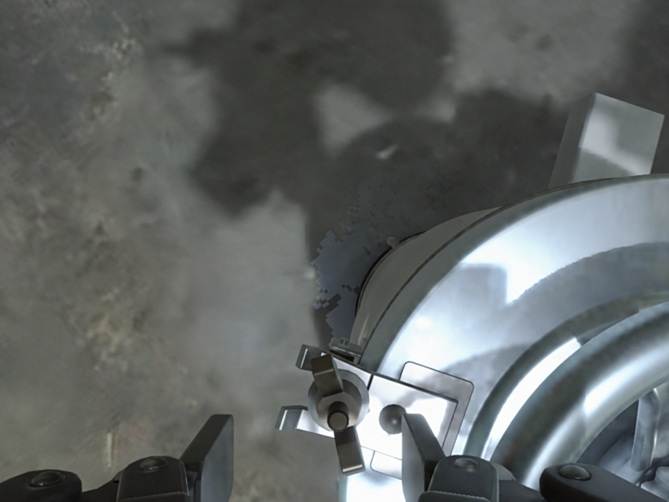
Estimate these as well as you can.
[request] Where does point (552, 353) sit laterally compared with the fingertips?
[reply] Right 7.4 cm.
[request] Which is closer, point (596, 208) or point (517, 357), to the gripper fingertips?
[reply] Point (517, 357).
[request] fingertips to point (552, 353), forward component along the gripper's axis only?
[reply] 1.8 cm.
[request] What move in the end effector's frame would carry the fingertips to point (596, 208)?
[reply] Right 8.9 cm, up 6.9 cm, forward 2.0 cm.
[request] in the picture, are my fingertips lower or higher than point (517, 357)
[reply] Lower.
